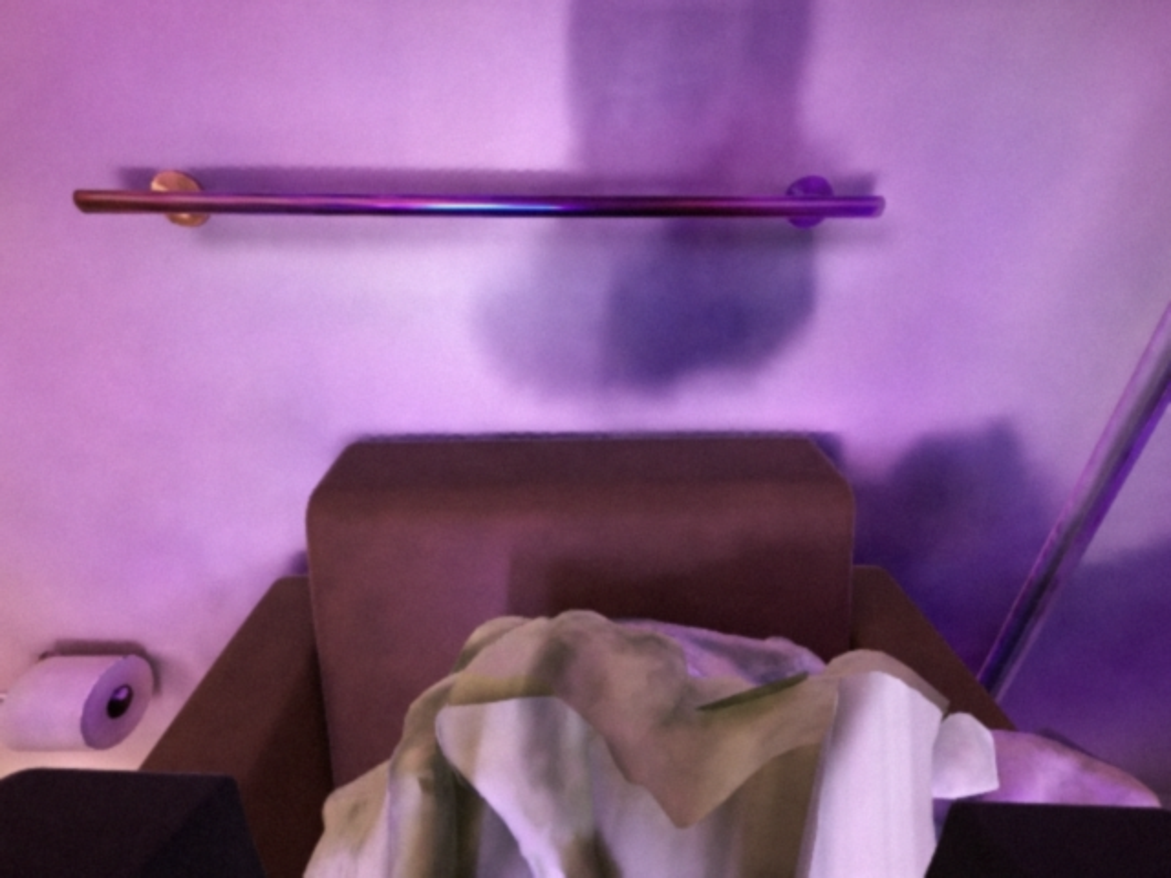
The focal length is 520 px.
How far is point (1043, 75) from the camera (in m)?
0.483
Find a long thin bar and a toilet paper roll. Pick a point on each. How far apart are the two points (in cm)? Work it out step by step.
Long thin bar: at (191, 196), depth ≈ 43.6 cm
Toilet paper roll: at (57, 699), depth ≈ 66.9 cm
Gap across the image ≈ 64.2 cm
Depth gap = 66.9 - 43.6 = 23.3 cm
Total distance = √(gap across the image² + depth gap²) = √(64.2² + 23.3²) = 68.3 cm
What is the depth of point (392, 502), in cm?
51.1
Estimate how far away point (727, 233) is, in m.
0.535
